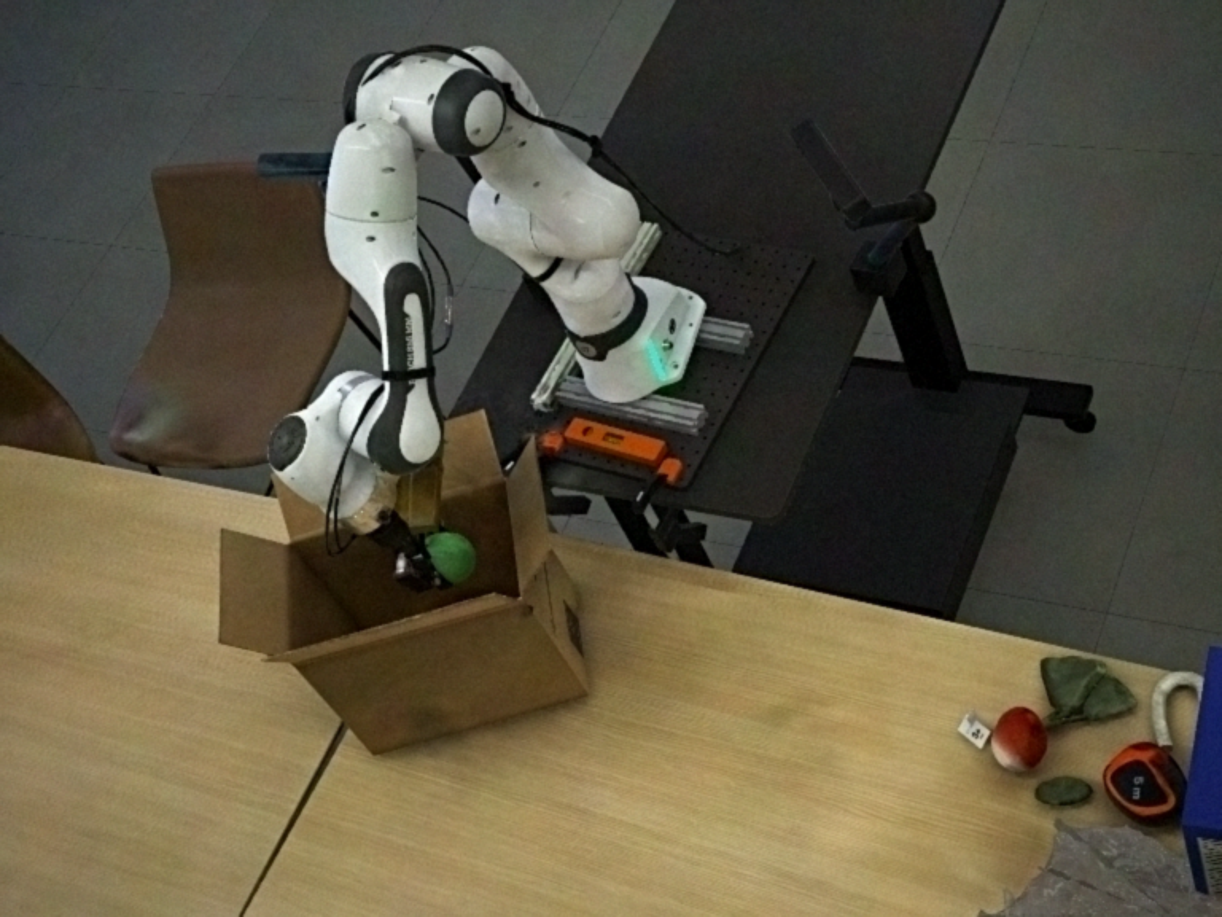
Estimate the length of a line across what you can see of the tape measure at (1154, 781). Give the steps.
True span ≈ 8.9 cm
Opposite edges: (1123, 813), (1175, 761)
Apparent span = √((1175 - 1123)² + (813 - 761)²) = 74 px
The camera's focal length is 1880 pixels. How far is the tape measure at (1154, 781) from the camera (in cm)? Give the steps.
Distance = focal length · true span / apparent span = 1880 · 8.9 / 74 = 226.1 cm
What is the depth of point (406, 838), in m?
2.61
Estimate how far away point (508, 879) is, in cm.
251.5
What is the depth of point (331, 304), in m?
3.69
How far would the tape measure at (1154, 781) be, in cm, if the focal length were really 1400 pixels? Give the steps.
Distance = focal length · true span / apparent span = 1400 · 8.9 / 74 = 168.4 cm
